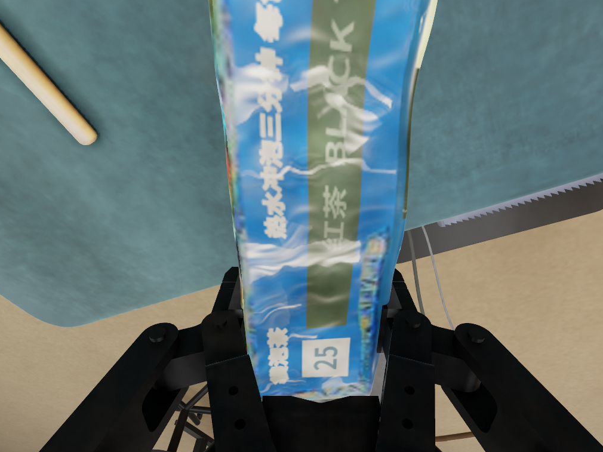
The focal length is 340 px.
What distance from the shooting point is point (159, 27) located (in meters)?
0.234

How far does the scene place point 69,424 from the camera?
0.083 m

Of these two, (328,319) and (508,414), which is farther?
(328,319)

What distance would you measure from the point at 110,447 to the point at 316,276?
7.0cm

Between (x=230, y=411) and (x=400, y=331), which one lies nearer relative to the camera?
(x=230, y=411)

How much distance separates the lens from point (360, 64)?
0.282 ft

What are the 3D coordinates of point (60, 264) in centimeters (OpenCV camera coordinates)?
(-28.3, 4.5, 40.2)

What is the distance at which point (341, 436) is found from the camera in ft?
0.269

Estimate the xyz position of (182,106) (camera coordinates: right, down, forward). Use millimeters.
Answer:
(-93, -93, 268)

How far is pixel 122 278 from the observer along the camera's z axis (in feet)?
1.341

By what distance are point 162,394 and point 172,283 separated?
12.35 inches

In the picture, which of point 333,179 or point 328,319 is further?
point 328,319

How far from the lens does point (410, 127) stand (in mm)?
96

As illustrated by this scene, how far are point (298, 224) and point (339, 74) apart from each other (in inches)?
1.69

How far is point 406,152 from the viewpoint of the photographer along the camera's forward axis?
97 mm

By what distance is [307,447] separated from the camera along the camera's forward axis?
0.080m

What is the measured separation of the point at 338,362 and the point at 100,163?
0.283 meters

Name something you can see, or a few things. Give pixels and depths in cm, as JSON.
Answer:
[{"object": "drumstick", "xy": [67, 114], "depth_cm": 26.6}]
